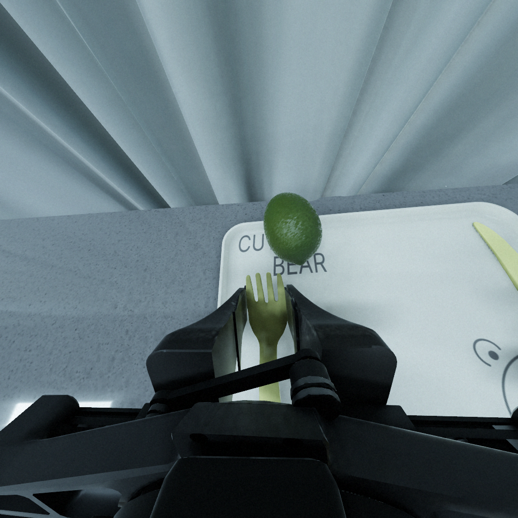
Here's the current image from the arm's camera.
Q: Which is closer to the gripper's jaws: the light yellow knife, or the dark green fruit?
A: the light yellow knife
B: the dark green fruit
A: B
